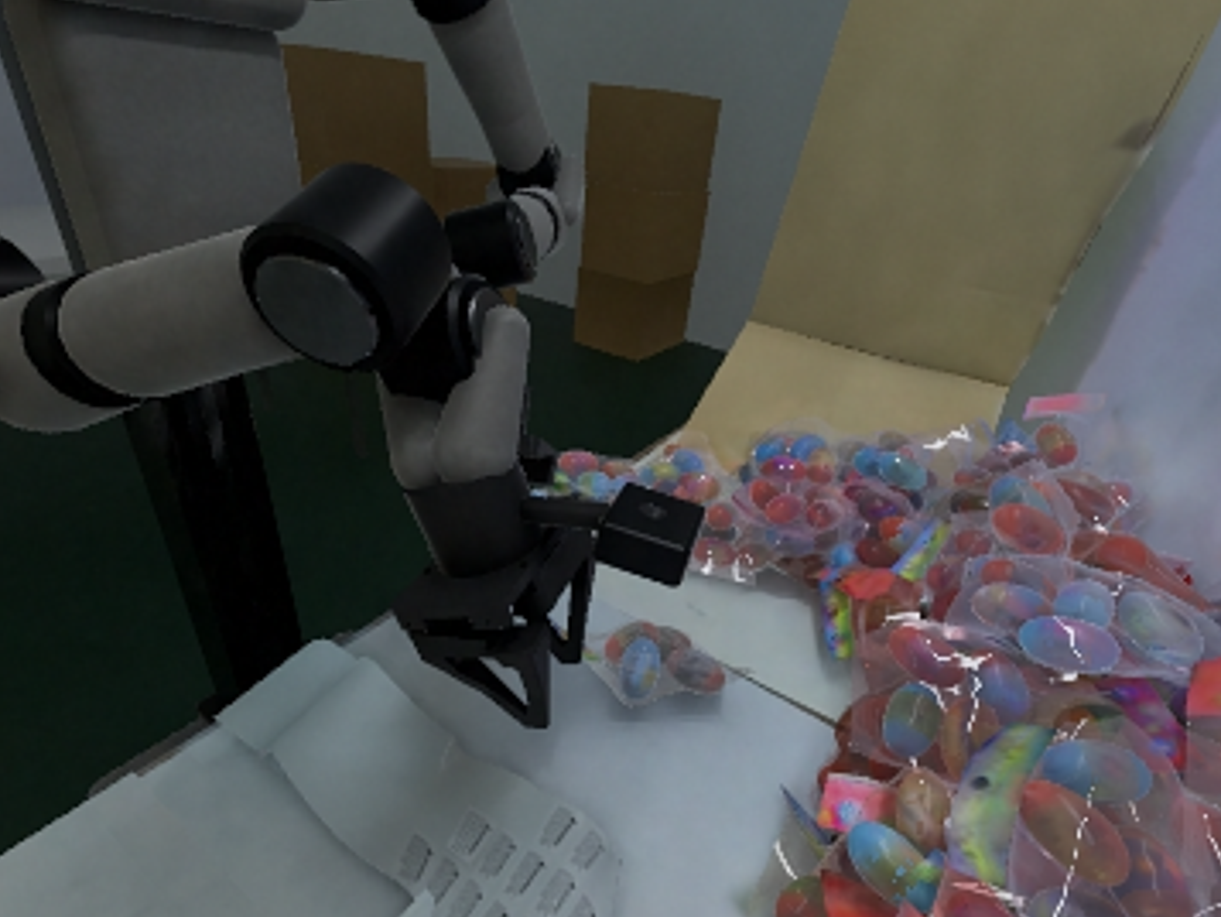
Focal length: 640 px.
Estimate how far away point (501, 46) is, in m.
0.600
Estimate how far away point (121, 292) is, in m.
0.271
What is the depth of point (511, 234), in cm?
47.9
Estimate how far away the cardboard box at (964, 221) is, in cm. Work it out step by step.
True size ≈ 33.6 cm
Edge pixels: (804, 141), (1073, 276)
Size in pixels = √((1073 − 804)² + (276 − 141)²) = 301 px
Depth = focal length × true size / size in pixels = 640 × 33.6 / 301 = 71.4 cm
